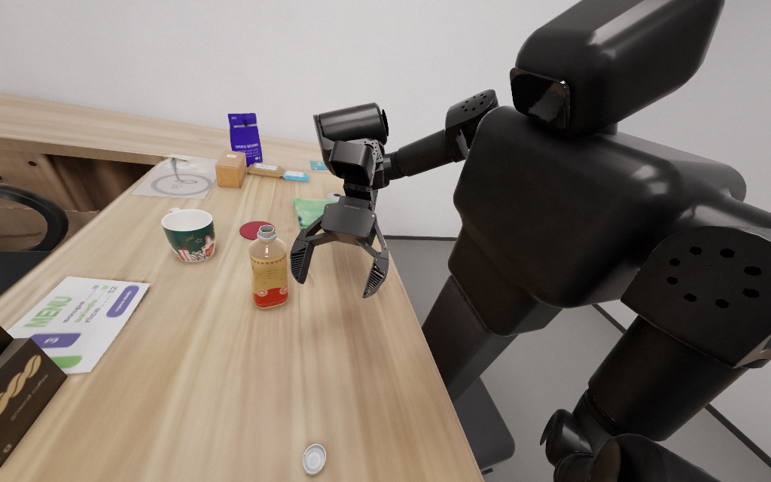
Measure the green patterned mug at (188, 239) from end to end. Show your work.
Physical span ≈ 12.2 cm
Opposite edges: (188, 209), (188, 261)
Span in the image = 261 - 209 = 52 px
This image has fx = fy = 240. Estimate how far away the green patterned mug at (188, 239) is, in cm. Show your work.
Distance = focal length * physical span / span in the image = 240 * 12.2 / 52 = 56.3 cm
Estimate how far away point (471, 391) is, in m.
0.984
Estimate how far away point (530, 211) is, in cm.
36.2
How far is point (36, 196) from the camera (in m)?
0.829
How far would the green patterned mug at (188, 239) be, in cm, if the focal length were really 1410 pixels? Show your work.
Distance = focal length * physical span / span in the image = 1410 * 12.2 / 52 = 330.8 cm
